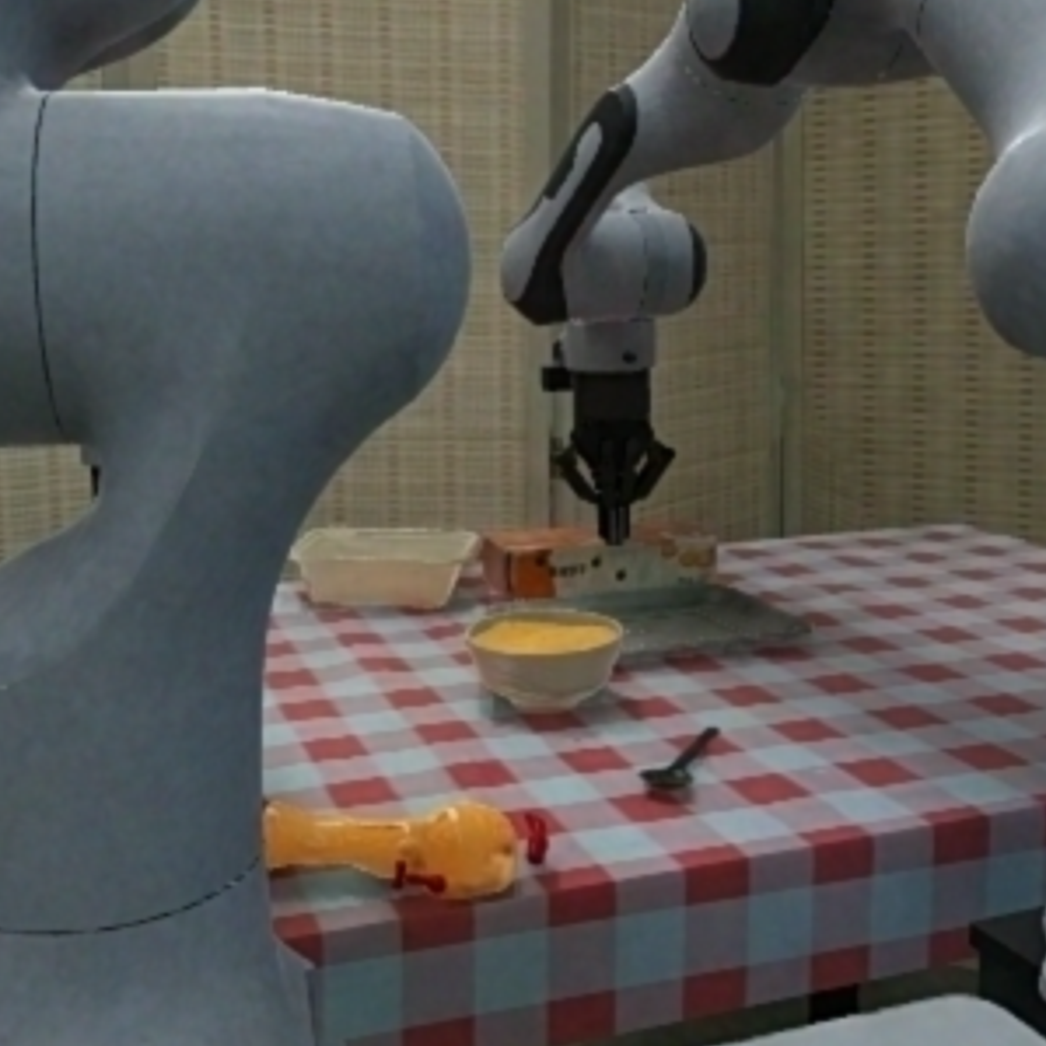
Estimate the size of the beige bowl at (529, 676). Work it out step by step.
True size ≈ 10.3 cm
Edges: (473, 661), (614, 661)
Apparent size = 614 − 473 = 141 px
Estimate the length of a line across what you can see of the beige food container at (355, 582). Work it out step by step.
True size ≈ 16.1 cm
Edges: (297, 563), (460, 569)
Apparent size = √((460 − 297)² + (569 − 563)²) = 163 px
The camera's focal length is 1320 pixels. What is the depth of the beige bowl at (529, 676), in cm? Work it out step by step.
Depth = focal length × true size / apparent size = 1320 × 10.3 / 141 = 96.4 cm
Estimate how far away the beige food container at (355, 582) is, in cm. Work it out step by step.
Depth = focal length × true size / apparent size = 1320 × 16.1 / 163 = 130.4 cm
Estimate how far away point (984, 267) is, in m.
0.550
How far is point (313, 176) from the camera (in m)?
0.378
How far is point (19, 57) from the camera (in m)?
0.408
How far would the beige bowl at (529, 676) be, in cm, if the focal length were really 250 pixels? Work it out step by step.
Depth = focal length × true size / apparent size = 250 × 10.3 / 141 = 18.3 cm
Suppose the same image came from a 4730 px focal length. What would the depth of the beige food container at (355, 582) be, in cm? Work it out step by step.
Depth = focal length × true size / apparent size = 4730 × 16.1 / 163 = 467.2 cm
